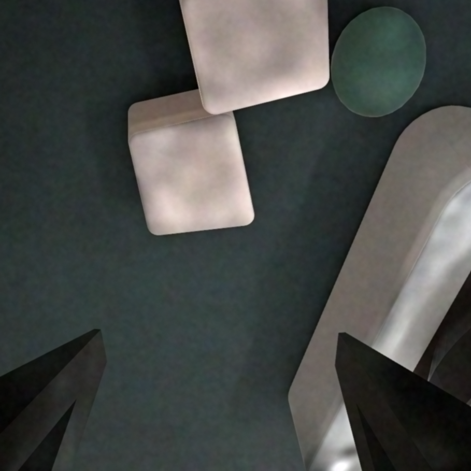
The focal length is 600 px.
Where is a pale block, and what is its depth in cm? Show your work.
Pixel: (277, 52)
Opposite edges: (188, 41), (327, 10)
Size in the image = sqrt((327 - 188)**2 + (41 - 10)**2) = 142 px
Real size ~ 4.0 cm
Distance from the camera = focal length * real size / size in the image = 600 * 4.0 / 142 = 16.9 cm
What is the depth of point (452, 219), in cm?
19.5
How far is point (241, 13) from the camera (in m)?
0.165
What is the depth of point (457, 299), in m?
0.222
